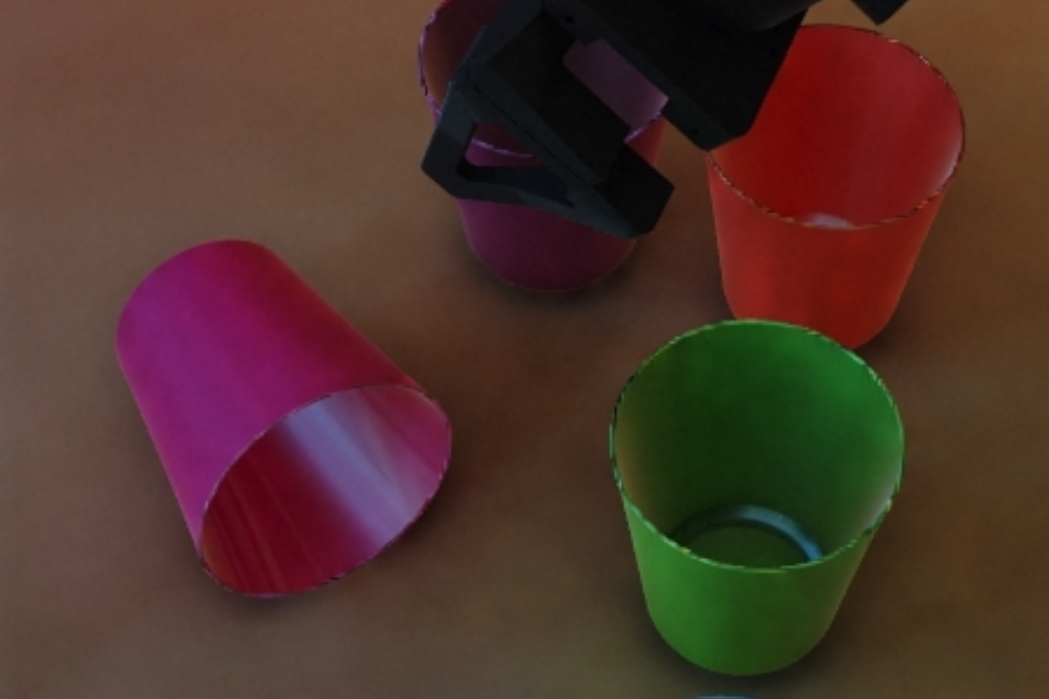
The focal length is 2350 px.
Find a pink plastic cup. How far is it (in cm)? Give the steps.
Position in the image: (230, 419)
Edges: (221, 241), (357, 568)
Size in pixels = sqrt((357 - 221)**2 + (568 - 241)**2) = 354 px
Physical size ~ 10.3 cm
Distance = focal length * physical size / size in pixels = 2350 * 10.3 / 354 = 68.4 cm
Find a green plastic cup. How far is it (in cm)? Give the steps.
Position in the image: (772, 475)
Edges: (661, 635), (815, 332)
Size in pixels = sqrt((815 - 661)**2 + (635 - 332)**2) = 340 px
Physical size ~ 9.7 cm
Distance = focal length * physical size / size in pixels = 2350 * 9.7 / 340 = 67.0 cm
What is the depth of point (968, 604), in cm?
69.1
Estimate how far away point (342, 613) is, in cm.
67.7
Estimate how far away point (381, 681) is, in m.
0.665
